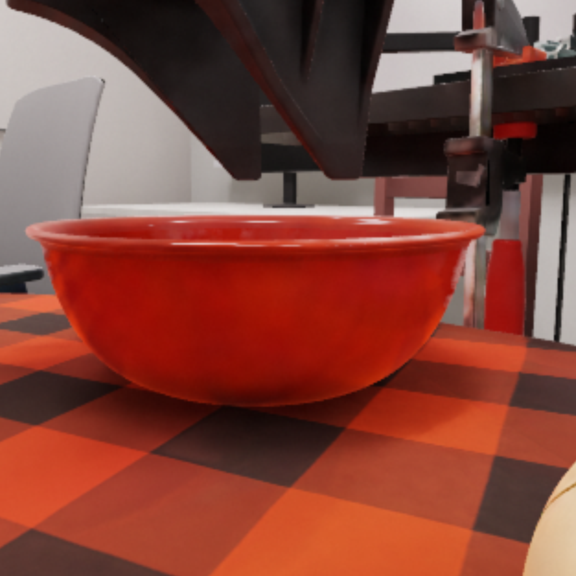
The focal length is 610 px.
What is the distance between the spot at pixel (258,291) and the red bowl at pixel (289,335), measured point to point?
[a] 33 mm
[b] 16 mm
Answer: b
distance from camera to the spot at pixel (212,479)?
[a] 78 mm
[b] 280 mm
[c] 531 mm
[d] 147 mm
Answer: d
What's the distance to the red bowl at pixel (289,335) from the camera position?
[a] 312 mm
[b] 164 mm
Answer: b
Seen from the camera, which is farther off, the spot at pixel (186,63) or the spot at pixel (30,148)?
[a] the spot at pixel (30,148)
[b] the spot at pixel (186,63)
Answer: a
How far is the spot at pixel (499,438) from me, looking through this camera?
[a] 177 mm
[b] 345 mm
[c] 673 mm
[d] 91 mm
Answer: a
